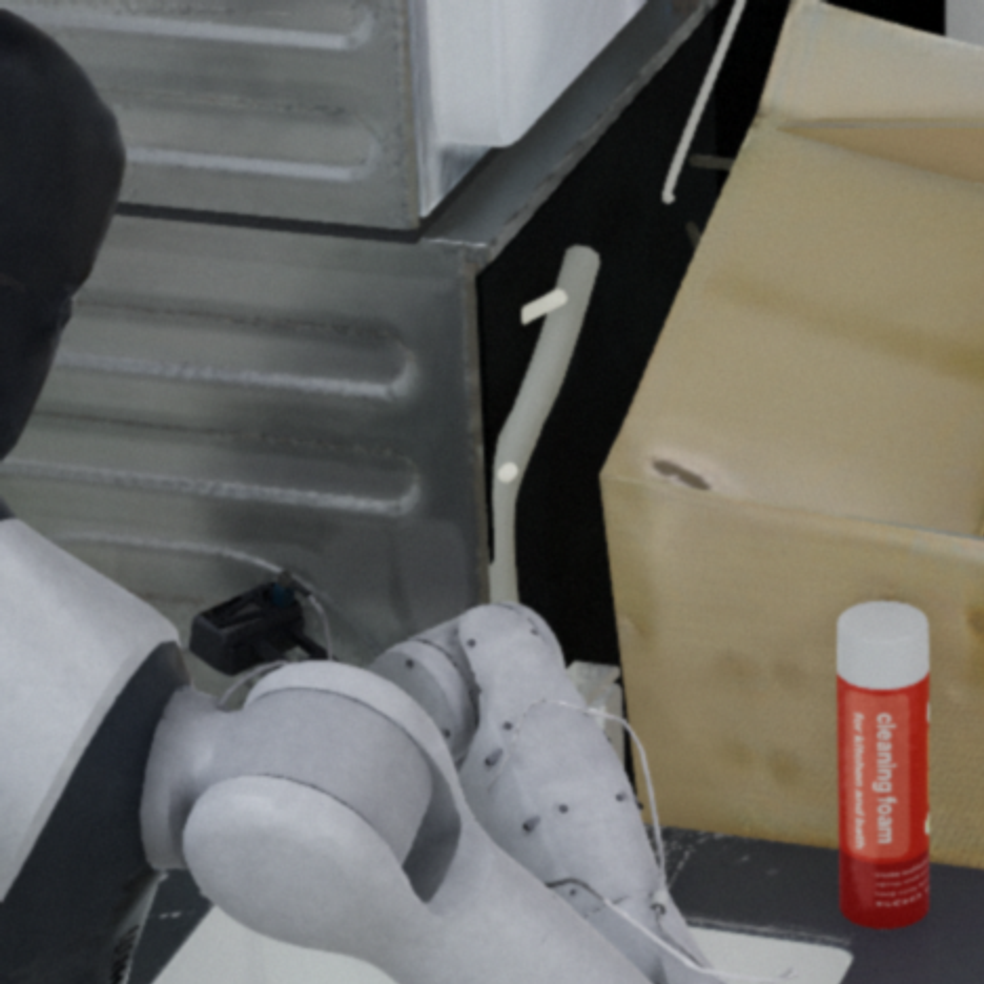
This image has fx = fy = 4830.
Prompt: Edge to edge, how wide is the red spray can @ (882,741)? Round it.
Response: A gripper closing on the red spray can @ (882,741) needs an opening of about 6 cm.

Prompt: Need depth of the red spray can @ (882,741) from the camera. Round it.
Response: Seen from the camera, the red spray can @ (882,741) lies at a depth of 312 cm.

